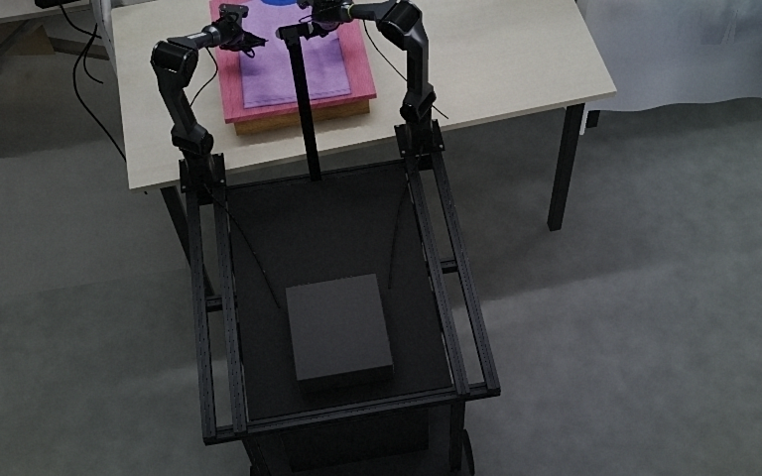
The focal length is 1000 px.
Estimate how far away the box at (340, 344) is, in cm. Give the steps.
Physical size ≈ 26.9 cm
Edge pixels: (329, 279), (347, 385)
Size in pixels = sqrt((347 - 329)^2 + (385 - 279)^2) = 108 px
Distance = focal length * physical size / size in pixels = 1000 * 26.9 / 108 = 249.1 cm
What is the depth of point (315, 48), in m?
2.865
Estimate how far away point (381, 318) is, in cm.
241.8
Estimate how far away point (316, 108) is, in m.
2.807
